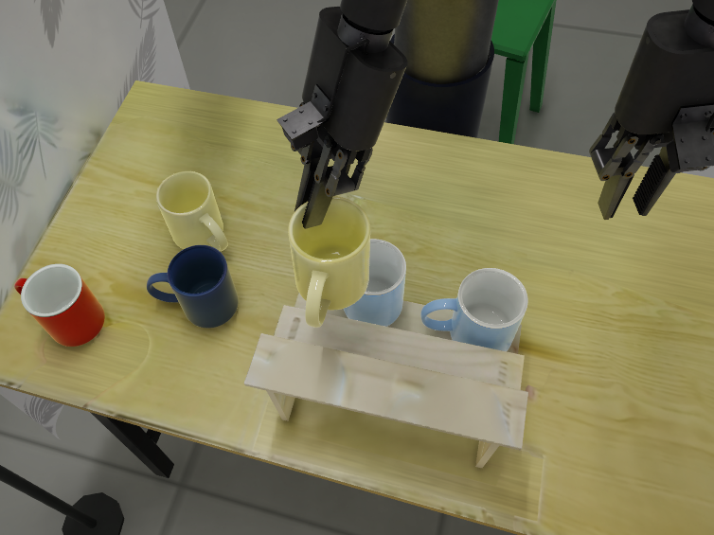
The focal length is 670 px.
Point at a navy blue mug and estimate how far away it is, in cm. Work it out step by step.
Position in the image: (194, 264)
Endpoints: (170, 263), (237, 308)
Size in the image = √((237 - 170)² + (308 - 263)²) = 81 px
Physical size ≈ 11.7 cm
Depth = focal length × physical size / size in the image = 670 × 11.7 / 81 = 96.8 cm
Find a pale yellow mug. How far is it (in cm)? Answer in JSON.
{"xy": [342, 249], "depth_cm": 73.6}
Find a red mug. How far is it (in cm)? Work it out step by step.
Position in the image: (41, 293)
Endpoints: (37, 270), (88, 341)
Size in the image = √((88 - 37)² + (341 - 270)²) = 87 px
Physical size ≈ 12.0 cm
Depth = focal length × physical size / size in the image = 670 × 12.0 / 87 = 92.4 cm
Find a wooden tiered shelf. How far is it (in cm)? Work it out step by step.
Position in the image: (489, 398)
Endpoints: (256, 346), (527, 401)
Size in the image = √((527 - 256)² + (401 - 346)²) = 277 px
Physical size ≈ 29.5 cm
Depth = focal length × physical size / size in the image = 670 × 29.5 / 277 = 71.4 cm
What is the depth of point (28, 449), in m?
1.635
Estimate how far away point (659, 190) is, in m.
0.594
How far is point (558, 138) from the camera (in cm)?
204.7
